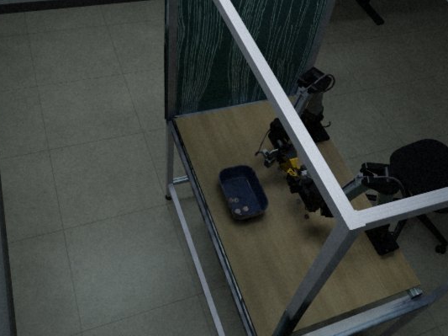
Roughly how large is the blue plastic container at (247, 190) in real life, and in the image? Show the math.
Physical span ~ 24.0 cm
Edges: (233, 166), (254, 216)
Apparent span = sqrt((254 - 233)**2 + (216 - 166)**2) = 54 px
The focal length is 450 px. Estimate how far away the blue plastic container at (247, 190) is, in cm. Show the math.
Depth = focal length * physical span / apparent span = 450 * 24.0 / 54 = 200.0 cm
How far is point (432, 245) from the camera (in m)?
2.811
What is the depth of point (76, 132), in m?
2.955
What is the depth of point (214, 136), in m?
2.110
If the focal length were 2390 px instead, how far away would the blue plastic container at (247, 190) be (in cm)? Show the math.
Depth = focal length * physical span / apparent span = 2390 * 24.0 / 54 = 1062.2 cm
